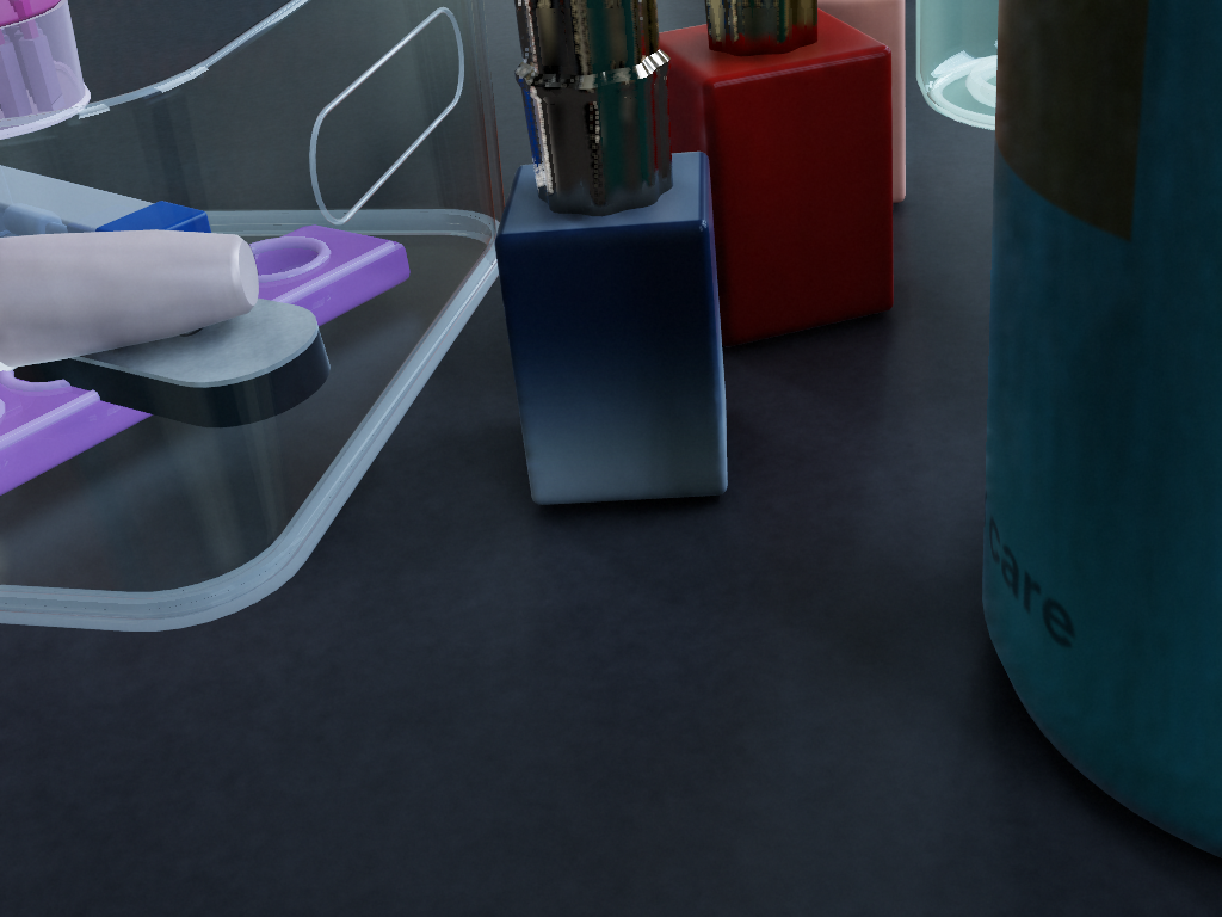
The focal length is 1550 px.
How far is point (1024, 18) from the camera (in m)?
0.123
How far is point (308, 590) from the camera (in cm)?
19.3
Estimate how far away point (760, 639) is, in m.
0.175
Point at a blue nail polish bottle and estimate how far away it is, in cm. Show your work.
Location: (652, 376)
Edges: (508, 337), (720, 322)
Apparent size = √((720 - 508)² + (337 - 322)²) = 213 px
Actual size ≈ 2.6 cm
Distance from the camera = focal length · actual size / apparent size = 1550 · 2.6 / 213 = 18.9 cm
